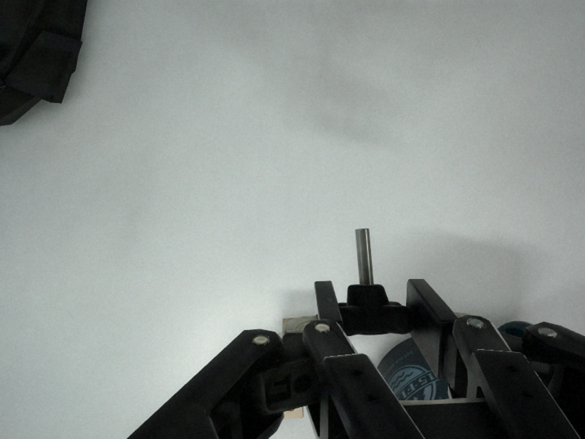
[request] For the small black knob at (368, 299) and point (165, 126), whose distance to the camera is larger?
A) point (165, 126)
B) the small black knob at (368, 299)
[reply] A) point (165, 126)
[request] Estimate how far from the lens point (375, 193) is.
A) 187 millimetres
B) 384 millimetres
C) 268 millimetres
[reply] C) 268 millimetres
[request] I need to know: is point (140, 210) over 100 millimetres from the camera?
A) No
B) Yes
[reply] B) Yes
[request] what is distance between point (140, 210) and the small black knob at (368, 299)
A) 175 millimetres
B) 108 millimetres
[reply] A) 175 millimetres
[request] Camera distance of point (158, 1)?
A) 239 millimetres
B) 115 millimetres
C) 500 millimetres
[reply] A) 239 millimetres
